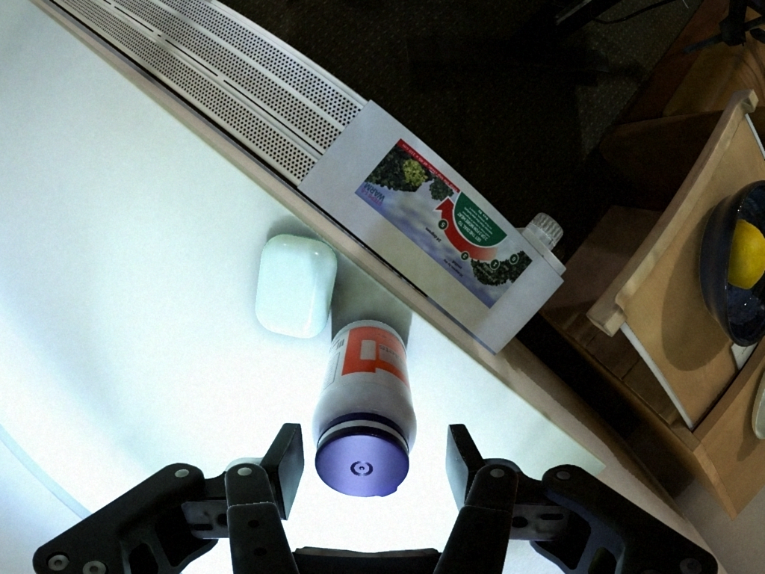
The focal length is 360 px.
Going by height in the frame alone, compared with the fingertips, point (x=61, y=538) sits lower.
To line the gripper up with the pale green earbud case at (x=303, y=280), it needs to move 4 cm to the left.
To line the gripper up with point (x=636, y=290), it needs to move 26 cm to the right.
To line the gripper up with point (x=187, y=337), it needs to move 14 cm to the left.
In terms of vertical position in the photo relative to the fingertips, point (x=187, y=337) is further up.
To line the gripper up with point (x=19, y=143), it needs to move 32 cm to the left.
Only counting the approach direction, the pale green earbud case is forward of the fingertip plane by 6 cm.
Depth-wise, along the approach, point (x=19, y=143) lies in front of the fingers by 5 cm.
